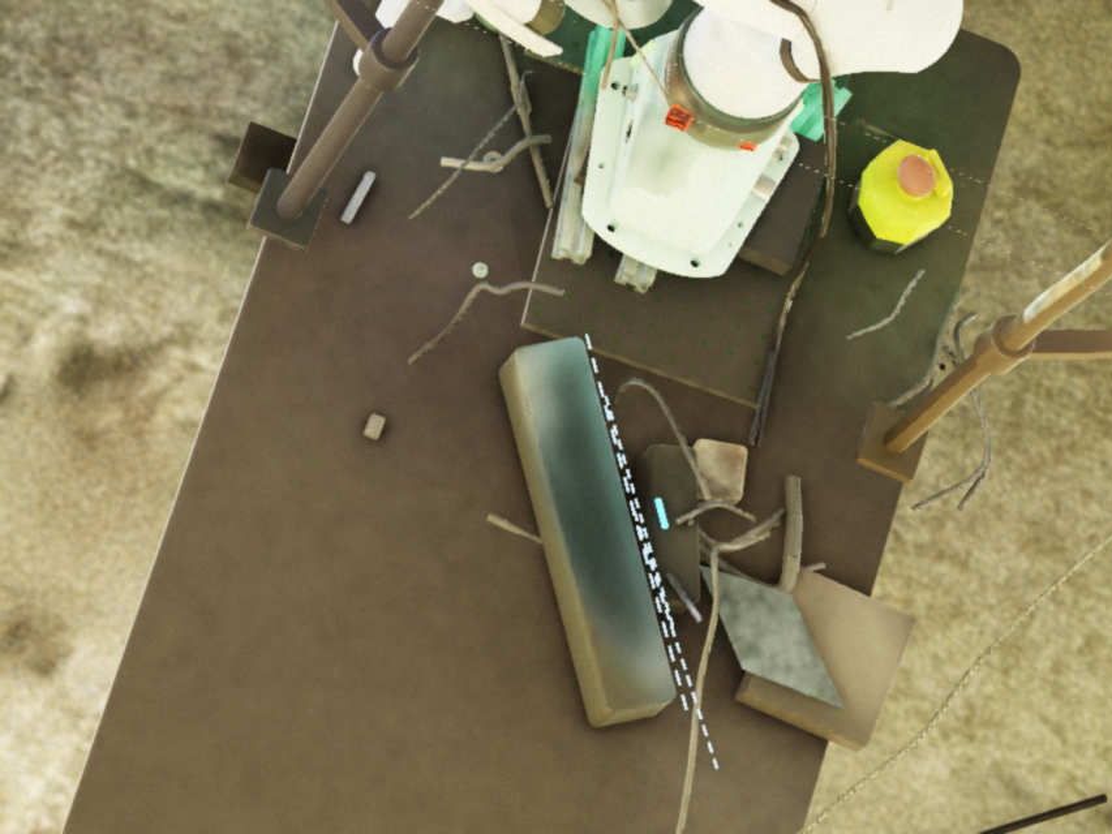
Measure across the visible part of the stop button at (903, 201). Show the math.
Physical span ≈ 8.6 cm
Edge pixels: (874, 158), (926, 235)
Span in pixels = √((926 - 874)² + (235 - 158)²) = 93 px
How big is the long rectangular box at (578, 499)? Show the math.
Physical span ≈ 33.8 cm
Edge pixels: (538, 344), (635, 719)
Span in pixels = √((635 - 538)² + (719 - 344)²) = 387 px
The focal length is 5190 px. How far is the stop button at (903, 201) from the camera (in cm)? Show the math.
Depth = focal length × physical span / span in pixels = 5190 × 8.6 / 93 = 479.9 cm
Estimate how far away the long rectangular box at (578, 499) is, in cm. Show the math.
Depth = focal length × physical span / span in pixels = 5190 × 33.8 / 387 = 453.3 cm
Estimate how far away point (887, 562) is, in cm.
540.3
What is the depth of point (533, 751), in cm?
445.4
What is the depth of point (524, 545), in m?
4.504
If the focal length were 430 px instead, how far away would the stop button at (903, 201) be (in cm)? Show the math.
Depth = focal length × physical span / span in pixels = 430 × 8.6 / 93 = 39.8 cm
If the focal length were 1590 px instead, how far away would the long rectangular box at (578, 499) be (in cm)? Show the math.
Depth = focal length × physical span / span in pixels = 1590 × 33.8 / 387 = 138.9 cm
